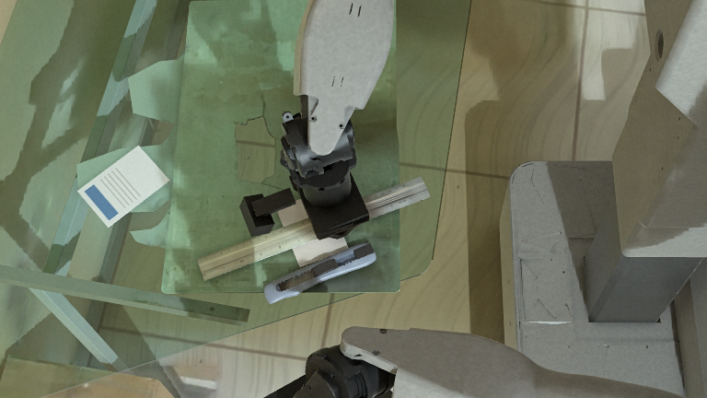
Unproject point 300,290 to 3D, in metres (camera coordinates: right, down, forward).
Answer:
(-0.065, 0.113, 1.252)

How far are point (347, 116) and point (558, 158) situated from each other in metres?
1.181

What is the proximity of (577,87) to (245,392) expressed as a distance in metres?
0.966

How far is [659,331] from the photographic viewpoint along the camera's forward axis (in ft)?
5.703

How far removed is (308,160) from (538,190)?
0.883 m

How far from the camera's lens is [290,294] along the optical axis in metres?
1.250

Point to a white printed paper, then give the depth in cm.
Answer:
[122, 177], 133.8 cm

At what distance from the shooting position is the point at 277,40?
1417 millimetres

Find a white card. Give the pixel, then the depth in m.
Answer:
(314, 254), 1.278 m

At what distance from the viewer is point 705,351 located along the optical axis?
5.249 feet

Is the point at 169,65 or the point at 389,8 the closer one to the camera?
the point at 389,8

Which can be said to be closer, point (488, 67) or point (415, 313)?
point (415, 313)

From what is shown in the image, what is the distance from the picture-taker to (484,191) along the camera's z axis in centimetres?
212.2

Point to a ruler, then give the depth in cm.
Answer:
[274, 244], 128.3 cm

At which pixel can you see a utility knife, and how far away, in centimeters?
(289,282), 126.0 centimeters

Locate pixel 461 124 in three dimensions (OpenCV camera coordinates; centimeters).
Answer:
(23.3, -15.9, 219.0)

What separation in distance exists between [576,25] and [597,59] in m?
0.099

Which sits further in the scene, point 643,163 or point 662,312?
point 662,312

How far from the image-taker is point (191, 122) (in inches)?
53.85

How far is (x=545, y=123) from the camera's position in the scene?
2.182 m

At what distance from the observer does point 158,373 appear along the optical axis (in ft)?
6.516
